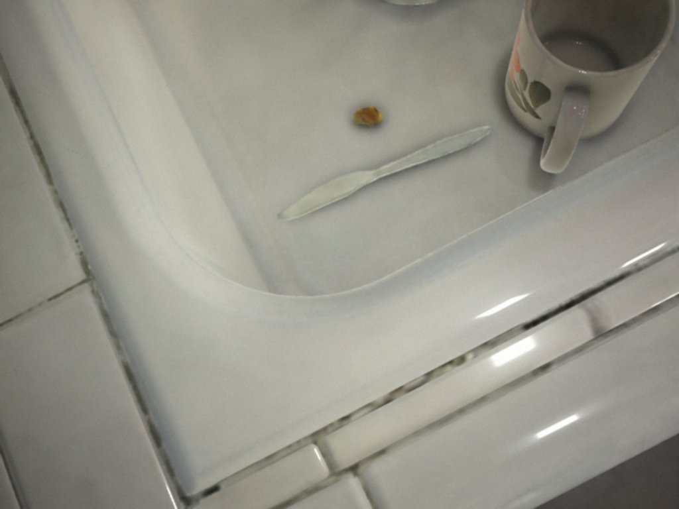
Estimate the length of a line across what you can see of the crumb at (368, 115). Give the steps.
Real size: about 1.9 cm
Opposite edges: (355, 112), (381, 118)
Size in pixels = sqrt((381 - 355)^2 + (118 - 112)^2) = 27 px
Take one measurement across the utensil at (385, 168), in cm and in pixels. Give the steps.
Real size: about 16.0 cm
Opposite edges: (278, 213), (488, 125)
Size in pixels = sqrt((488 - 278)^2 + (213 - 125)^2) = 228 px
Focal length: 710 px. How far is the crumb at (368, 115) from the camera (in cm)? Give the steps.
Depth = focal length * real size / size in pixels = 710 * 1.9 / 27 = 50.0 cm
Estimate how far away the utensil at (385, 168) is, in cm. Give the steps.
Depth = focal length * real size / size in pixels = 710 * 16.0 / 228 = 49.8 cm
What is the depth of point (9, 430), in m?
0.275
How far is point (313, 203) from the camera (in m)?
0.497
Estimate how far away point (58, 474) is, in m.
0.270
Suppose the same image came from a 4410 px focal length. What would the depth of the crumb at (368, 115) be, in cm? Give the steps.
Depth = focal length * real size / size in pixels = 4410 * 1.9 / 27 = 310.3 cm
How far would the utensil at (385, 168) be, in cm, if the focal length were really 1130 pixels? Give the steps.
Depth = focal length * real size / size in pixels = 1130 * 16.0 / 228 = 79.3 cm
